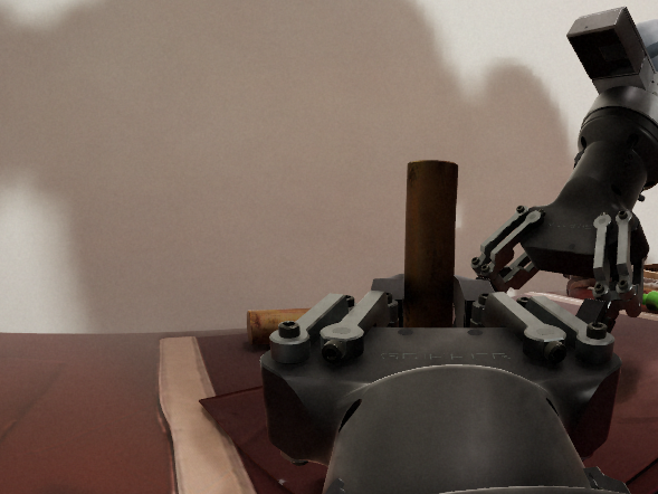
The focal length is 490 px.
**Question:** Depth estimate for point 446,170, please.
**Answer:** 0.203 metres

**Question:** Depth reading at point 553,206?
**Answer:** 0.293 metres

**Question:** the depth at point 540,234?
**Answer:** 0.285 metres

**Question:** How far into the scene is point 428,294, counting from the camera?
**Answer:** 0.210 metres

